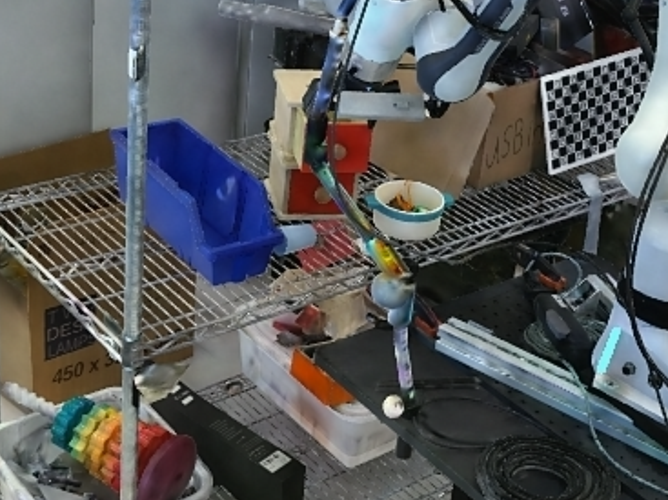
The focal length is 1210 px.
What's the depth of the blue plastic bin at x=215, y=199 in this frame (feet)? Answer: Around 6.8 ft.
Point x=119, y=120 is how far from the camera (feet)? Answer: The depth is 9.8 ft.
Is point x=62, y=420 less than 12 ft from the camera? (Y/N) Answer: Y
